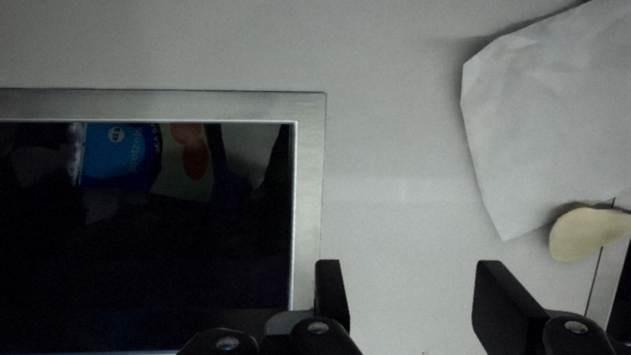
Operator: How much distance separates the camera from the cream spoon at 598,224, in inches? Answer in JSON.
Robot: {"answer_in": 14.1}
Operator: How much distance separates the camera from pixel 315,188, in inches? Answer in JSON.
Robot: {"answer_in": 13.2}
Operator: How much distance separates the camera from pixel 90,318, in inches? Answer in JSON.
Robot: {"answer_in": 15.6}
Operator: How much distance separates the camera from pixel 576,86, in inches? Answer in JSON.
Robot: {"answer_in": 12.8}
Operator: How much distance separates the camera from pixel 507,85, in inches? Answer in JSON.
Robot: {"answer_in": 12.6}
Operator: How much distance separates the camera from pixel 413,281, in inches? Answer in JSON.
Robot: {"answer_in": 14.3}
